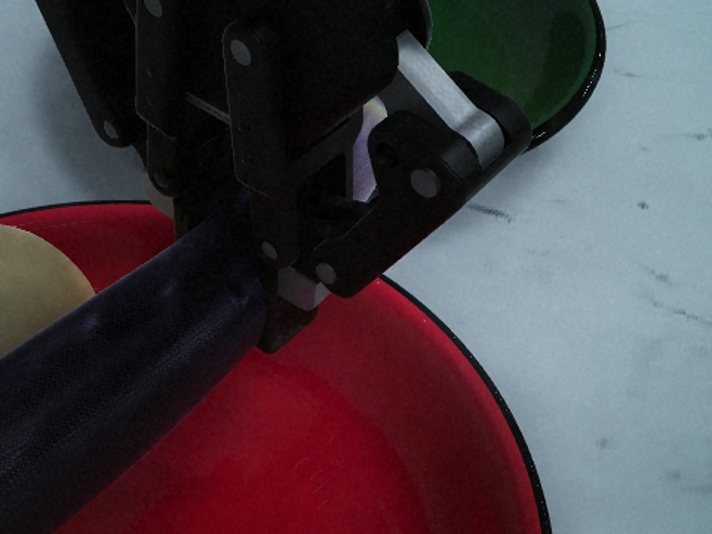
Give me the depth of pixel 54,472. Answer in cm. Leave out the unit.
24.5
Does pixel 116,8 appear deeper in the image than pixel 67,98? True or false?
False.
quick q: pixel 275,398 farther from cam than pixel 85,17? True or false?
True.
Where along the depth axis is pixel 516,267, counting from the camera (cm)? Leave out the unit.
40.3
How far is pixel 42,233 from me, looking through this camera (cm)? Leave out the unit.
35.4
